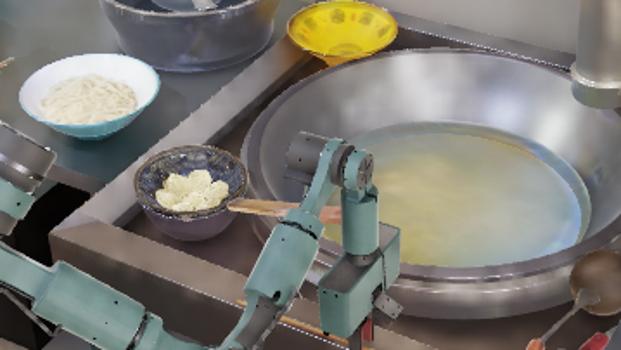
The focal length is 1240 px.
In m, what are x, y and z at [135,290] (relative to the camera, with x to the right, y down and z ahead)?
(-0.263, 0.173, 1.871)

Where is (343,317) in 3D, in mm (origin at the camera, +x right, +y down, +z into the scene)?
(41, 178, 1551)

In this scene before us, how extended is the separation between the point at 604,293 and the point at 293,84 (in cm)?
79.0

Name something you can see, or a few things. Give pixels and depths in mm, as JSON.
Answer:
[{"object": "yellow patterned bowl", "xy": [365, 26], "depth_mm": 2440}, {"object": "long ladle", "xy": [590, 279], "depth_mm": 1835}]

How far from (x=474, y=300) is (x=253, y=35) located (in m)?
0.80

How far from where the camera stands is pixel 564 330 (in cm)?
180.6

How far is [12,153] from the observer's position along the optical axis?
1.35 meters

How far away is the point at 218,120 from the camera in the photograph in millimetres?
2203

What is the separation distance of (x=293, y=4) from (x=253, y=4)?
29.1 centimetres

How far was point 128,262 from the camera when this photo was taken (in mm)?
1851

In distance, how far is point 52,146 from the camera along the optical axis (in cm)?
216.9

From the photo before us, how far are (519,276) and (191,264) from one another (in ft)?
1.59

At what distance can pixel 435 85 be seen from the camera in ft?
7.68

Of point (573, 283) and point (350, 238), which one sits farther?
point (573, 283)

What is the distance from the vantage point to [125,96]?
2.20 m

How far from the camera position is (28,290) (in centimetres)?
138.7

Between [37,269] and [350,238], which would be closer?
[37,269]

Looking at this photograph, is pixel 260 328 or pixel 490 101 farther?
pixel 490 101
